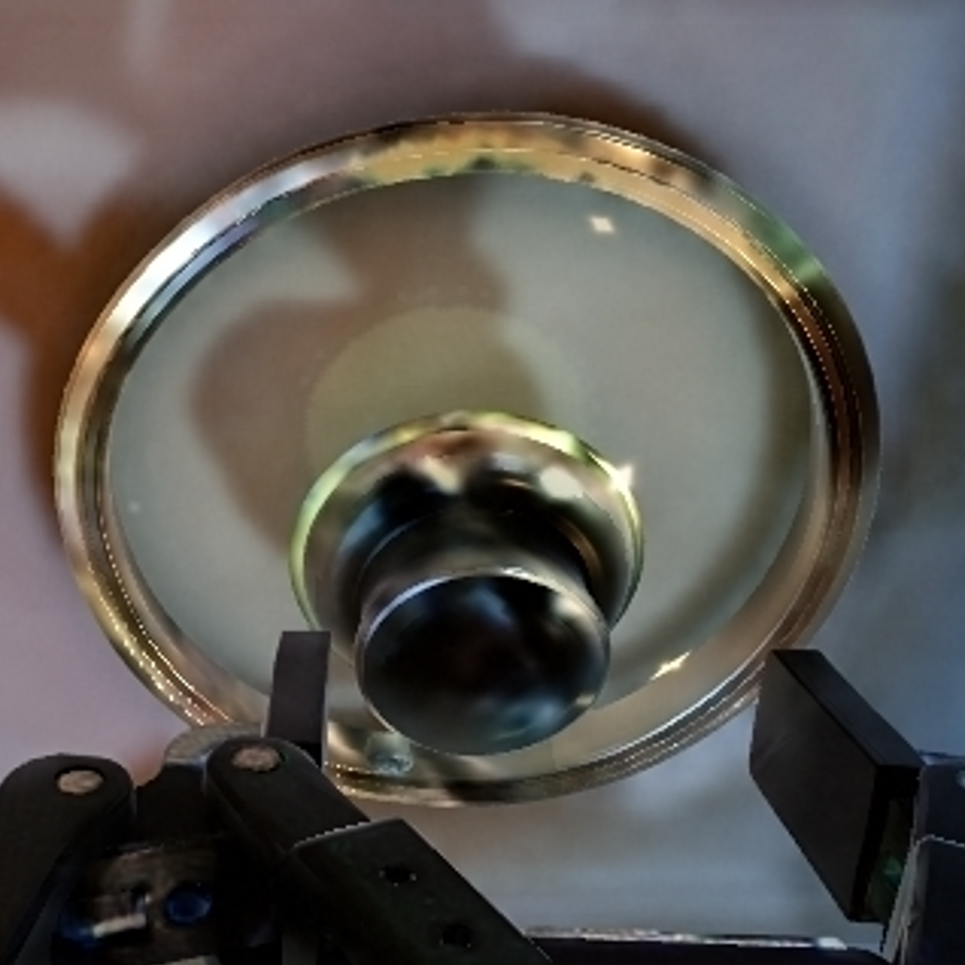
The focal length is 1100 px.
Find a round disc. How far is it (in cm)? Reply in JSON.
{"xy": [678, 468], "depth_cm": 19.2}
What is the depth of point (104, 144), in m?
0.18
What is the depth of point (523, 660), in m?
0.18
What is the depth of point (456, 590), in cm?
17.4
